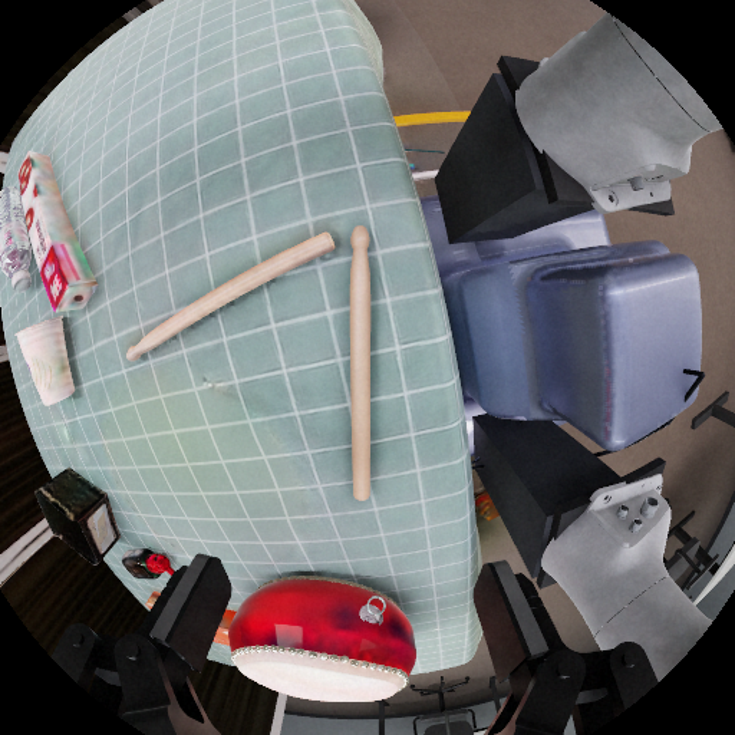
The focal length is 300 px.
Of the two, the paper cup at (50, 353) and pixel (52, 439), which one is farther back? Pixel (52, 439)
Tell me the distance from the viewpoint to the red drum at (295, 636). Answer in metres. 0.203 metres
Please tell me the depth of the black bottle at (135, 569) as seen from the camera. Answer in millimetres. 280 millimetres
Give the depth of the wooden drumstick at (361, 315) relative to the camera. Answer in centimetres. 21.5 centimetres
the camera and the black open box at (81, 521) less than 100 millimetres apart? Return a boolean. False
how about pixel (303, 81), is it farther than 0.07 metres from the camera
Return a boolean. True
